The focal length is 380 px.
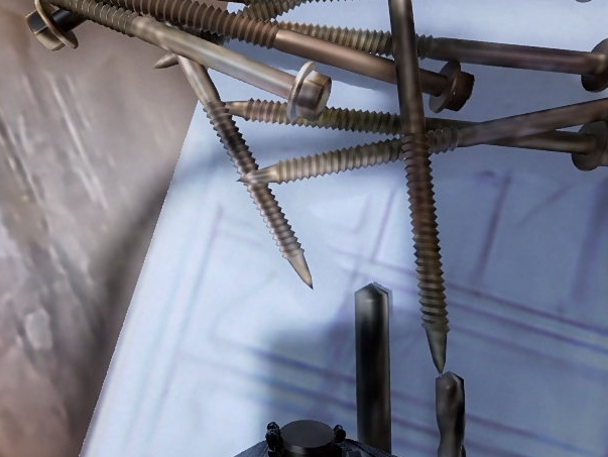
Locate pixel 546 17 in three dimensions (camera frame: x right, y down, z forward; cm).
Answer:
(6.4, -5.6, 10.3)

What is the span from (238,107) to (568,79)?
0.087 metres

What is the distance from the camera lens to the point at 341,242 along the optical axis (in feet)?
0.330

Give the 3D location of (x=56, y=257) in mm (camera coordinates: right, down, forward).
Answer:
(-67, 8, 100)

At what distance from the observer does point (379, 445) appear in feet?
0.298

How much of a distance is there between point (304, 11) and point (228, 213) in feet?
0.189

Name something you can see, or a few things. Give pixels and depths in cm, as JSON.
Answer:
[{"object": "metal fastener", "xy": [317, 45], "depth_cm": 8.8}, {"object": "roofing screw", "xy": [598, 62], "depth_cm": 9.4}]

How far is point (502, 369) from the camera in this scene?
101mm

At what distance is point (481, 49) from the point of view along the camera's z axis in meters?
0.093

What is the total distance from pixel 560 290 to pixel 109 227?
0.396ft

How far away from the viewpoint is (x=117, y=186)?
10.1cm

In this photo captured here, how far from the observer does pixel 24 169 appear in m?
0.100

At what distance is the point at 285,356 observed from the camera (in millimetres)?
100

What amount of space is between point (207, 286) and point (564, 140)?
0.312ft

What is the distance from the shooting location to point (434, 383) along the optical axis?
0.331 ft
